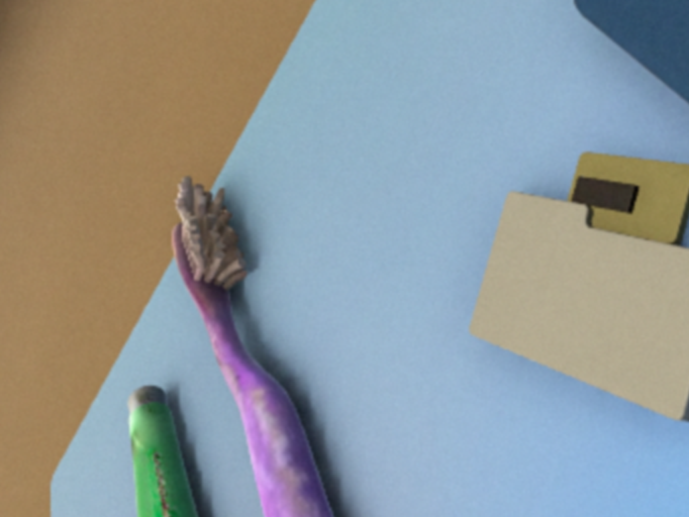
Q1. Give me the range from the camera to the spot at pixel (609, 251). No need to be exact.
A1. 11 cm.

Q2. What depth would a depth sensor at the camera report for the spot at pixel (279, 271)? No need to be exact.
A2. 20 cm.

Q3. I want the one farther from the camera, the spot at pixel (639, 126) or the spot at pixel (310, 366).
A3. The spot at pixel (310, 366).

